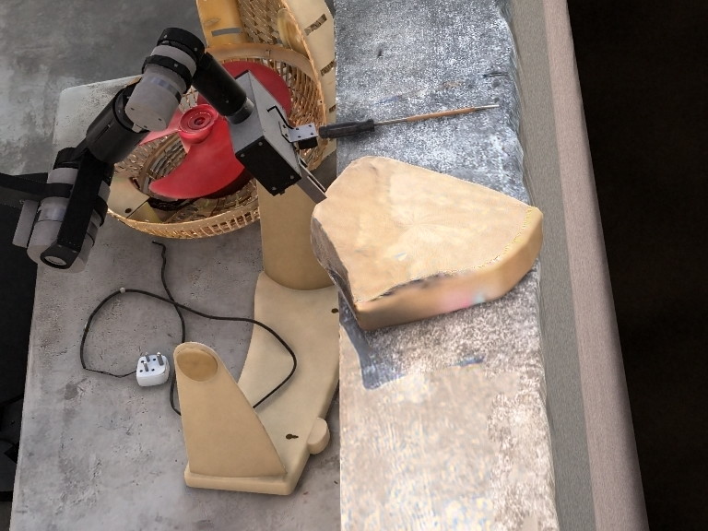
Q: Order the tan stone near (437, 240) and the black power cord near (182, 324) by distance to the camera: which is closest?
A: the tan stone
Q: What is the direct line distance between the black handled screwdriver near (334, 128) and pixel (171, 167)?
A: approx. 2.2 feet
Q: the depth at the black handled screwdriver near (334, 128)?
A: approx. 12.0 feet
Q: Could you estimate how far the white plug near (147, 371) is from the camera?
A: approx. 12.9 feet
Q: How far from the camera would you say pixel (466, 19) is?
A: approx. 12.5 feet
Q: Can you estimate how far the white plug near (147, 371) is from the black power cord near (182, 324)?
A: approx. 0.4 feet
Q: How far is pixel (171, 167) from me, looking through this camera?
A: approx. 14.0 feet
